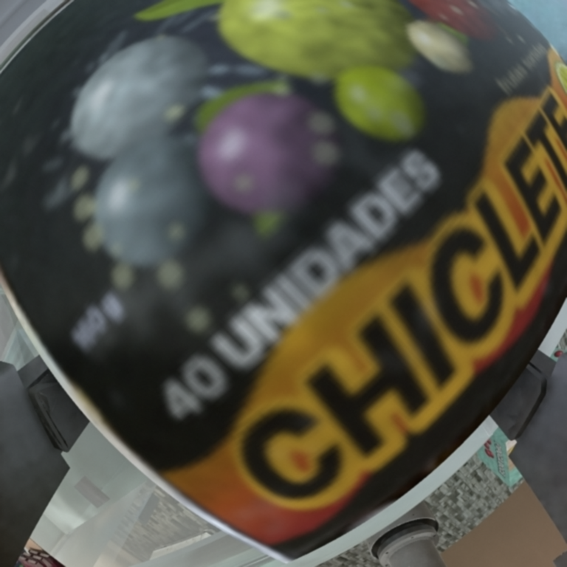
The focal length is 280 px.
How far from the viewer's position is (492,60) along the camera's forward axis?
2.9cm

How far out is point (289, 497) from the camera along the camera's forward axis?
0.099ft

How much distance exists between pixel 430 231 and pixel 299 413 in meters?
0.026

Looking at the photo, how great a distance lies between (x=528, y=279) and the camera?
30 mm

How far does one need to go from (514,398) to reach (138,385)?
0.064 meters

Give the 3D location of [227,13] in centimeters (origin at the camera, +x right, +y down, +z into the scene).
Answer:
(-0.9, -4.2, 2.9)

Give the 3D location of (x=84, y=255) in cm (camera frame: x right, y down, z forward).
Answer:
(-2.5, -0.4, 2.9)

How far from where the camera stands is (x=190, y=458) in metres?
0.030

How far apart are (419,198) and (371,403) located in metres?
0.025

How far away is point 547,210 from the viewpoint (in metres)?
0.030

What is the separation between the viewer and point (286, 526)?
0.030 metres

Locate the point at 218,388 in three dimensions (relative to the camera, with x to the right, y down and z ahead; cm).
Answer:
(-0.7, 1.2, 3.0)

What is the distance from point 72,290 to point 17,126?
36mm

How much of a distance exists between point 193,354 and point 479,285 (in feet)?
0.118

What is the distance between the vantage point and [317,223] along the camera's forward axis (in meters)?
0.030

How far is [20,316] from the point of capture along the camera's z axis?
0.029m

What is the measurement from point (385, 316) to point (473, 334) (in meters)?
0.013

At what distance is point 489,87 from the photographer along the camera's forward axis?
0.097 feet
